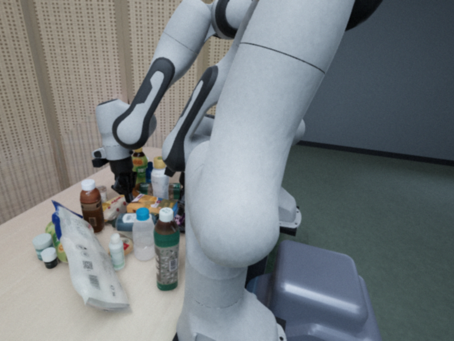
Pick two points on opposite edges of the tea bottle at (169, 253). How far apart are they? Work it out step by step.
Actual size ≈ 5.5 cm
Endpoints: (154, 255), (178, 253)
Apparent size = √((178 - 154)² + (255 - 253)²) = 24 px
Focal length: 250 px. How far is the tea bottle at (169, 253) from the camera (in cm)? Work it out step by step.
Distance from the camera = focal length × actual size / apparent size = 250 × 5.5 / 24 = 57.3 cm
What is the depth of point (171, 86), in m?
1.571
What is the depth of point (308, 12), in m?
0.244
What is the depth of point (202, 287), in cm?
40.0
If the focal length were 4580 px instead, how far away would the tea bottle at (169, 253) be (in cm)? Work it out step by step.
Distance from the camera = focal length × actual size / apparent size = 4580 × 5.5 / 24 = 1049.6 cm
